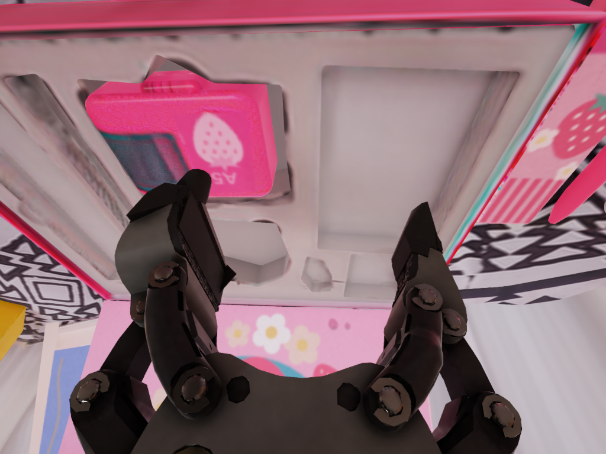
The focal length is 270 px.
### how much to nudge the hand left or right for the pink stick at column 597, row 165
I need it in cm. Count right as positive.
+19.9

### Please estimate how far the surface at column 324, row 320 lies ahead of the gripper tips along its pointing axis. I need it in cm.
1.1

### Does the surface at column 516, row 96 appear on the left or right relative to the tool tip?
right

### how much further forward from the gripper tips to the pink stick at column 597, row 165
I need it in cm.
7.5

